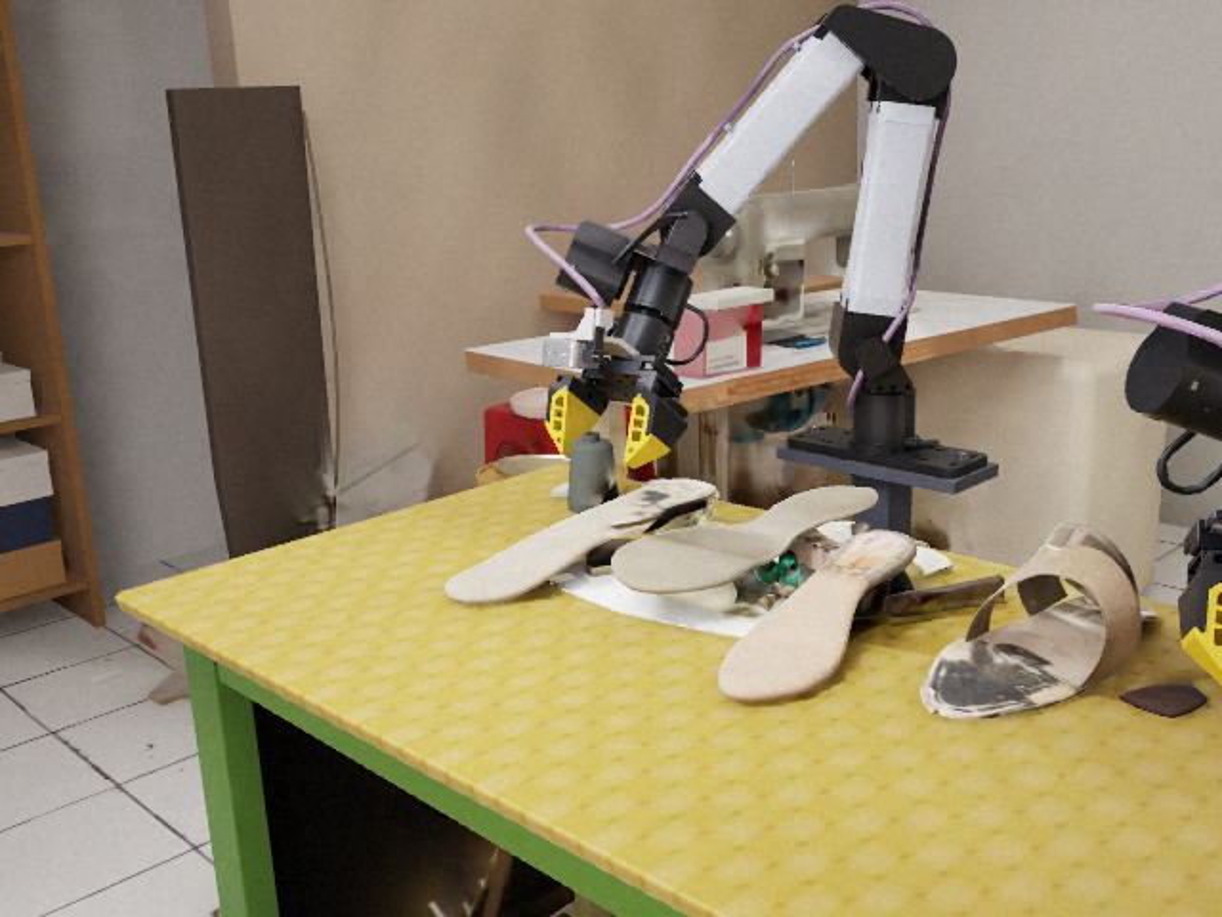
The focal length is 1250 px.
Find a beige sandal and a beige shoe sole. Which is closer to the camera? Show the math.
Beige sandal: pixel (997, 682), depth ~ 78.1 cm
Beige shoe sole: pixel (524, 568), depth ~ 98.7 cm
Compare the depths: 78.1 < 98.7
Answer: beige sandal
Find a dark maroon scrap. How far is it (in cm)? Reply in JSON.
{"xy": [1156, 696], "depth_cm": 76.5}
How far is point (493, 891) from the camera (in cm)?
133.6
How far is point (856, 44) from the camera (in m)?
1.116
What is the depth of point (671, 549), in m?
0.947
